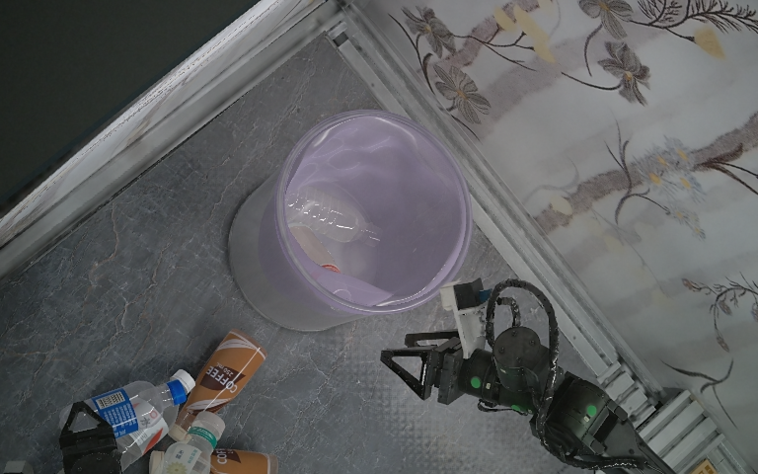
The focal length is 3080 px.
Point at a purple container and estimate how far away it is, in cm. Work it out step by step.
Pixel: (417, 256)
Edge pixels: (373, 109), (373, 313)
Size in the image = 313 - 109 = 204 px
Actual size ~ 25.8 cm
Depth = focal length * actual size / size in the image = 3080 * 25.8 / 204 = 389.5 cm
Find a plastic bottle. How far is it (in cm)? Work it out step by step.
Pixel: (125, 409)
Edge pixels: (123, 386), (140, 430)
Size in the image = sqrt((140 - 123)**2 + (430 - 386)**2) = 47 px
Actual size ~ 5.9 cm
Depth = focal length * actual size / size in the image = 3080 * 5.9 / 47 = 386.6 cm
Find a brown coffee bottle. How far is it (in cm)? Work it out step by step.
Pixel: (221, 384)
Edge pixels: (183, 428), (252, 338)
Size in the image = sqrt((252 - 183)**2 + (428 - 338)**2) = 113 px
Actual size ~ 14.7 cm
Depth = focal length * actual size / size in the image = 3080 * 14.7 / 113 = 400.7 cm
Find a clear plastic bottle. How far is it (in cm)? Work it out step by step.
Pixel: (298, 202)
Edge pixels: (314, 229), (329, 194)
Size in the image = sqrt((329 - 314)**2 + (229 - 194)**2) = 38 px
Actual size ~ 5.2 cm
Depth = focal length * actual size / size in the image = 3080 * 5.2 / 38 = 421.5 cm
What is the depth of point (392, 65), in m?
4.313
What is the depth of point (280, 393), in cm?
409.9
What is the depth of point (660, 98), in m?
3.851
